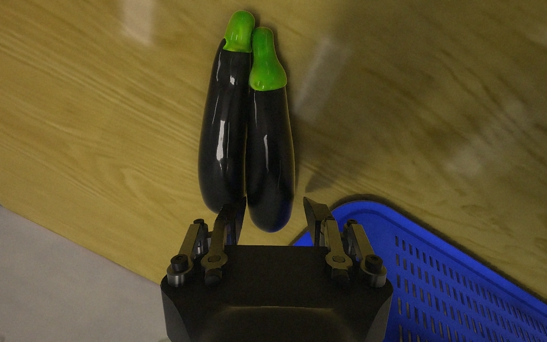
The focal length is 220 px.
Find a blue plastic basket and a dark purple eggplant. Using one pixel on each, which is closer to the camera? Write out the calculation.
Blue plastic basket: pixel (374, 225), depth ≈ 19.2 cm
Dark purple eggplant: pixel (266, 96), depth ≈ 15.1 cm
Comparison: 15.1 < 19.2
Closer to the camera: dark purple eggplant
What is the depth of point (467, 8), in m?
0.129
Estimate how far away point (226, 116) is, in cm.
15.9
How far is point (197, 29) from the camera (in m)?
0.164
